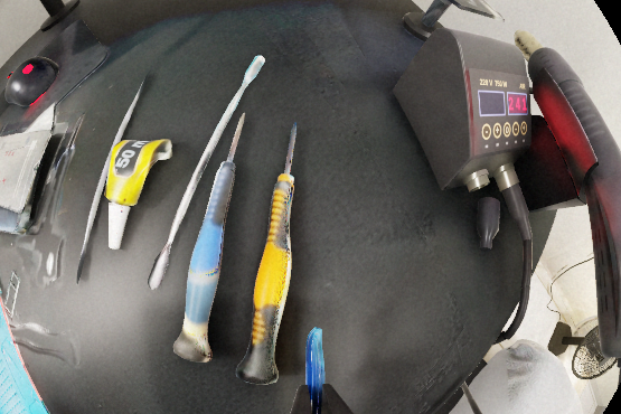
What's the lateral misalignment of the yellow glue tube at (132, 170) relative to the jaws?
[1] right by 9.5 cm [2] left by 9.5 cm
[2]
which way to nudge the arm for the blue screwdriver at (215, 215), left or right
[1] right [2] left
[2]
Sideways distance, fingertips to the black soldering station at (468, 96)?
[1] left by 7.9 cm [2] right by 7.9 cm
[2]
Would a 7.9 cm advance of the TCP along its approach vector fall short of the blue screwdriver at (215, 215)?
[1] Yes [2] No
[2]
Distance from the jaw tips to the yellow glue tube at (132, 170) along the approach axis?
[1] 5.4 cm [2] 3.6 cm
[1]
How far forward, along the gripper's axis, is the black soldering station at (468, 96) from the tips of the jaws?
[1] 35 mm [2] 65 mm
[1]
